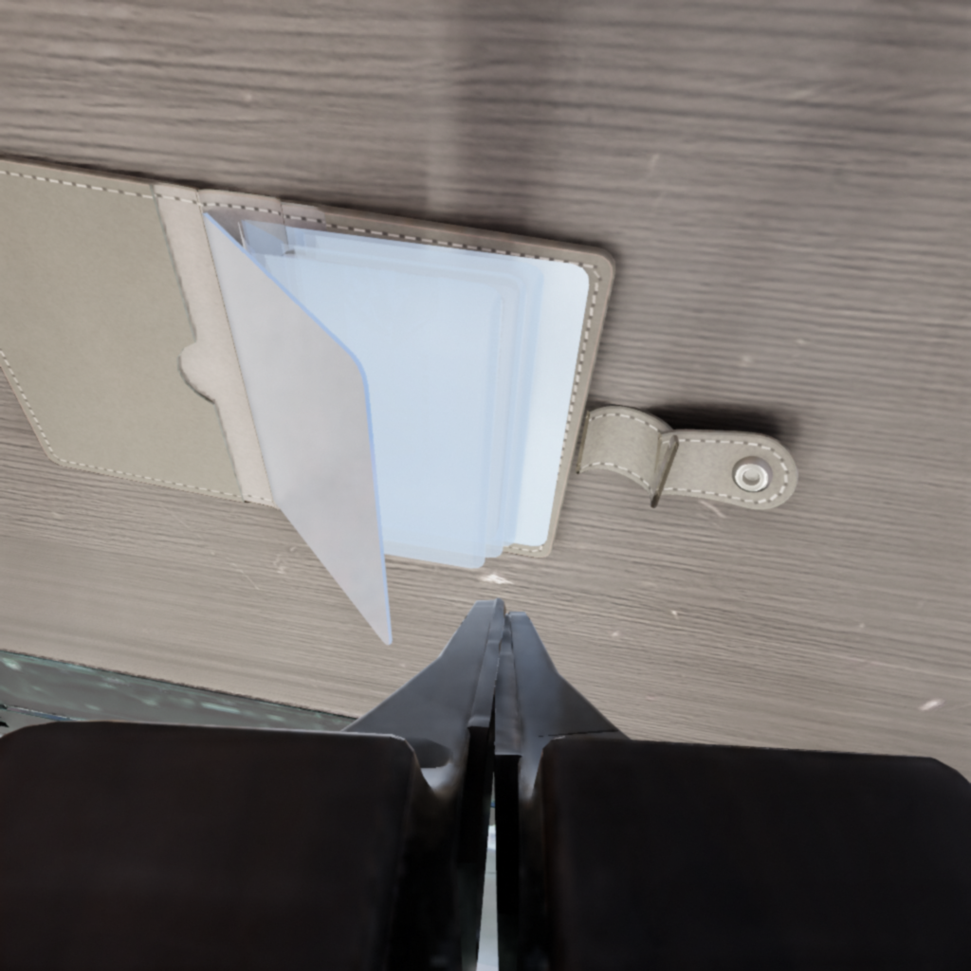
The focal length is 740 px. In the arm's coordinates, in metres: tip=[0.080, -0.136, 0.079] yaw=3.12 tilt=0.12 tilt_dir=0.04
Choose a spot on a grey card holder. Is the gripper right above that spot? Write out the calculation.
Grey card holder: pixel (229, 344)
Going straight down, the gripper lands at: (541, 406)
Error right in the image ≈ -0.081 m
Error up in the image ≈ 0.007 m
Image right, in the arm's axes = (cos(yaw), sin(yaw)) = (cos(3.12), sin(3.12)) = (-1.000, 0.022)
Image up, in the arm's axes = (-sin(yaw), cos(yaw)) = (-0.022, -1.000)
Move = error right × image right + error up × image up = -0.081 × (-1.000, 0.022) + 0.007 × (-0.022, -1.000) = (0.081, -0.009) m
Target = tip + move = (0.080, -0.136) + (0.081, -0.009) = (0.161, -0.145) m
Distance to move = √(0.081² + (-0.009)²) = 0.081 m
Lined up (within 0.02 m)? 0.081 ≥ 0.02, so no
